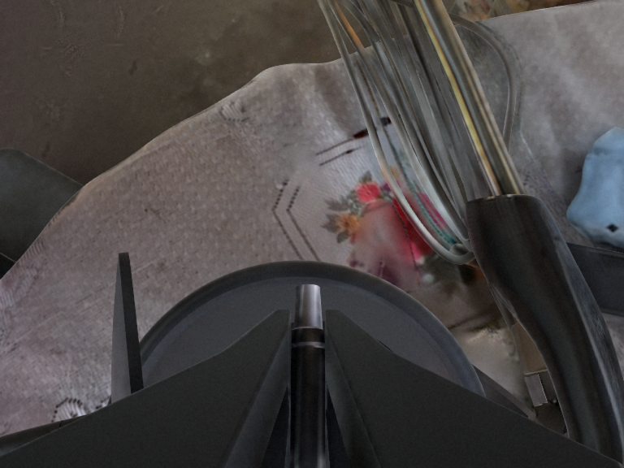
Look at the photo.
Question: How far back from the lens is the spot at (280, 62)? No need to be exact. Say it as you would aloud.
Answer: One hundred forty-one centimetres

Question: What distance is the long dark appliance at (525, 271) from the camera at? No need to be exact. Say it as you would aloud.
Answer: Thirty-nine centimetres

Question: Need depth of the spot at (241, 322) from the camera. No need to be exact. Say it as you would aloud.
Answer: Thirty-four centimetres

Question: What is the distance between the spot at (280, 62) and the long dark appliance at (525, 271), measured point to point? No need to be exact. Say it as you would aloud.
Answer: One hundred nine centimetres

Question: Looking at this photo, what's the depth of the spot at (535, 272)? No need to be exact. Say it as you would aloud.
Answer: Thirty-nine centimetres

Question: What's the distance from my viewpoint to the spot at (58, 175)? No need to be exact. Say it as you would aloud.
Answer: One hundred seventeen centimetres

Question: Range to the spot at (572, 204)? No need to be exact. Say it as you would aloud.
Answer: Forty-four centimetres

